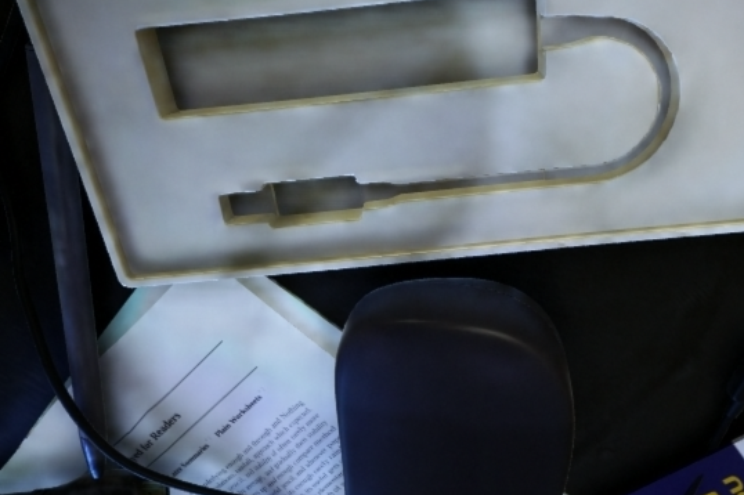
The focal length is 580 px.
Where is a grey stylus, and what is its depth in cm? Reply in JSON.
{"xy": [80, 322], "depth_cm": 19.6}
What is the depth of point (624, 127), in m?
0.165
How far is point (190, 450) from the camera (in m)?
0.228
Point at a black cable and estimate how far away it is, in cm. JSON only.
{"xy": [50, 372], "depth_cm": 19.7}
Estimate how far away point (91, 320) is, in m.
0.200
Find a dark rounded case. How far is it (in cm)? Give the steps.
Location: (455, 394)
Edges: (337, 423), (574, 423)
Apparent size = 574 - 337 = 237 px
Actual size ≈ 7.3 cm
Depth = focal length × actual size / apparent size = 580 × 7.3 / 237 = 17.9 cm
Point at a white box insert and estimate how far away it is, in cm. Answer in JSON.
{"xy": [401, 32], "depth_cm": 16.5}
